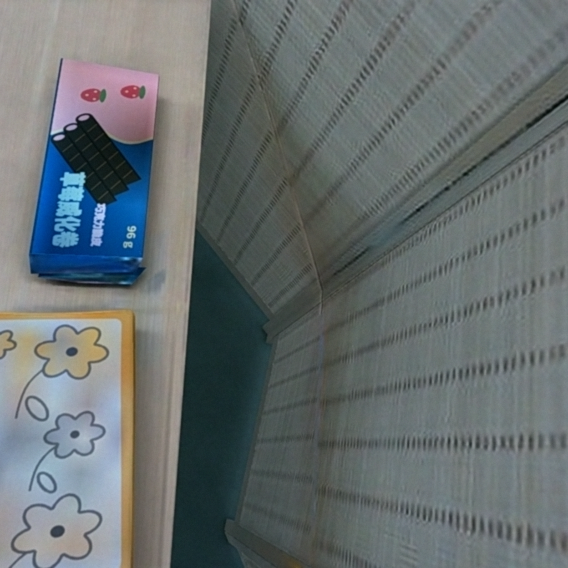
- Camera-to-point at (526, 409) range? Use a full sentence.
- From the lens, the point at (526, 409) is about 39.0 cm away.
- Along the viewing direction, how far away is the point at (56, 507)? Use a full sentence.
- The range from the camera to the point at (56, 507) is 35.2 cm.
- What's the z-distance of the point at (343, 349) from the camera? Use a full sentence.
- Looking through the camera, the point at (343, 349) is about 78.5 cm away.
- Depth to the point at (169, 6), please. Use a full sentence.
- The z-distance from the camera to the point at (169, 6) is 60.6 cm.
- closer one? the point at (64, 145) / the point at (116, 20)
Use a full sentence.
- Looking at the point at (64, 145) and the point at (116, 20), what sits nearer the lens is the point at (64, 145).
